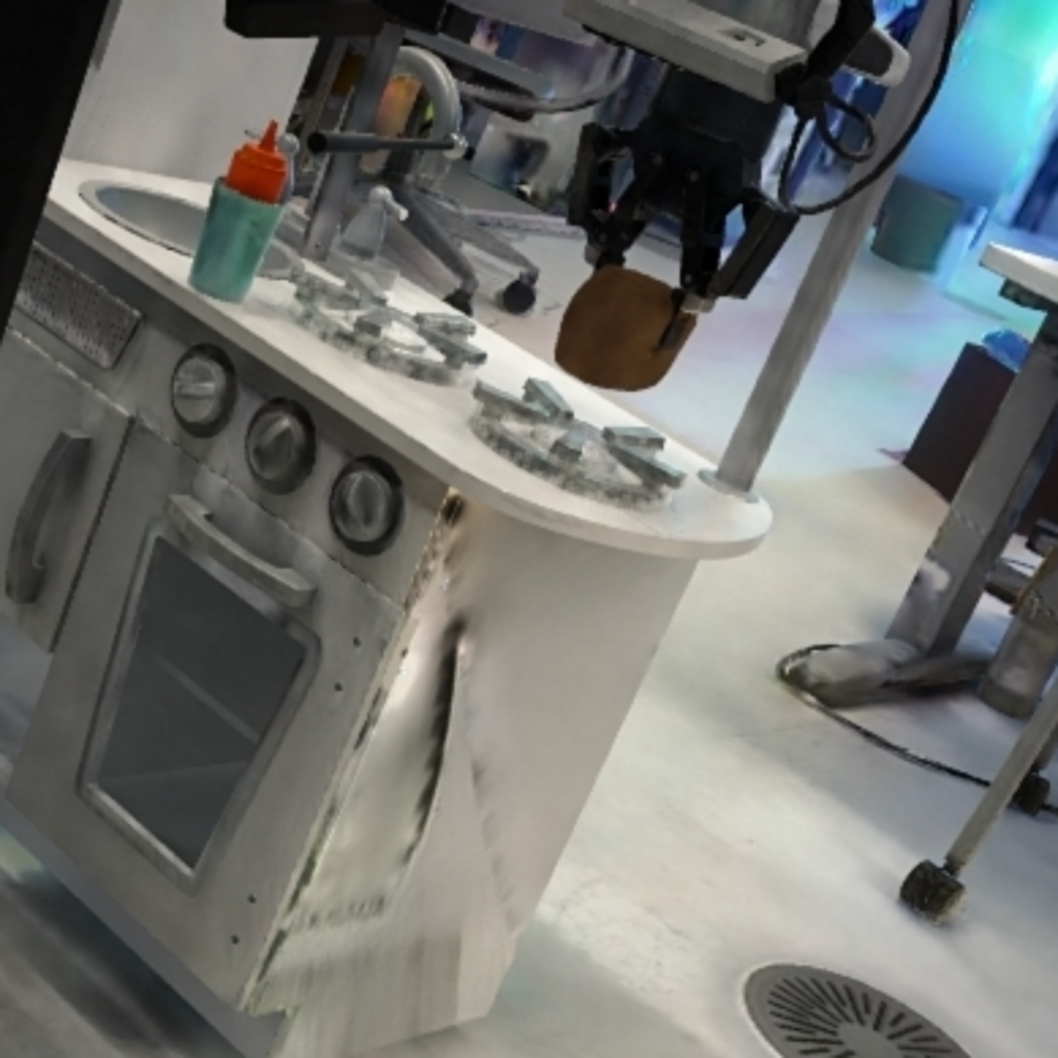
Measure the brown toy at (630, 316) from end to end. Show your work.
True size ≈ 7.3 cm
Endpoints: (595, 388), (651, 274)
Size in the image = √((651 − 595)² + (388 − 274)²) = 127 px
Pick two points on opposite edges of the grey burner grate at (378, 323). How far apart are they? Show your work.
True size ≈ 13.3 cm
Endpoints: (288, 282), (478, 369)
Size in the image = √((478 − 288)² + (369 − 282)²) = 209 px
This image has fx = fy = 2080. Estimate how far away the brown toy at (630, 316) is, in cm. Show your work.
Depth = focal length × true size ÷ size in the image = 2080 × 7.3 ÷ 127 = 119.6 cm
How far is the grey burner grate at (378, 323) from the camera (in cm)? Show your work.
Depth = focal length × true size ÷ size in the image = 2080 × 13.3 ÷ 209 = 132.4 cm
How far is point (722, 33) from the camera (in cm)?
108.4
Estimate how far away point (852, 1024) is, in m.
1.768
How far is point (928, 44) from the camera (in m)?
1.253
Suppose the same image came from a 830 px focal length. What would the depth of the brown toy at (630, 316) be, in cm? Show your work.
Depth = focal length × true size ÷ size in the image = 830 × 7.3 ÷ 127 = 47.7 cm
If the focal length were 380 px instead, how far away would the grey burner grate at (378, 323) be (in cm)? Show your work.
Depth = focal length × true size ÷ size in the image = 380 × 13.3 ÷ 209 = 24.2 cm
